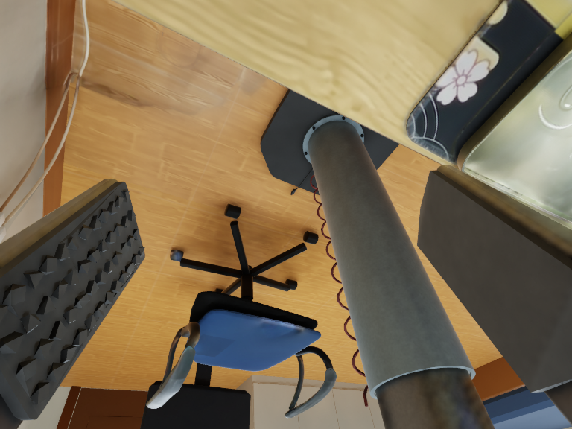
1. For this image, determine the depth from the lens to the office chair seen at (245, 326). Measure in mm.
about 1098 mm
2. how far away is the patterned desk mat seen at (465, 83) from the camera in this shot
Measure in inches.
about 9.2 in
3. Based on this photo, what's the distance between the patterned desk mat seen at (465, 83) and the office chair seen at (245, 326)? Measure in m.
about 1.030 m
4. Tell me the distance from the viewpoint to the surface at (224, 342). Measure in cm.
about 116.4 cm
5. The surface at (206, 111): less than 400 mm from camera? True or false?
false
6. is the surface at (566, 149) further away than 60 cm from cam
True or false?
false
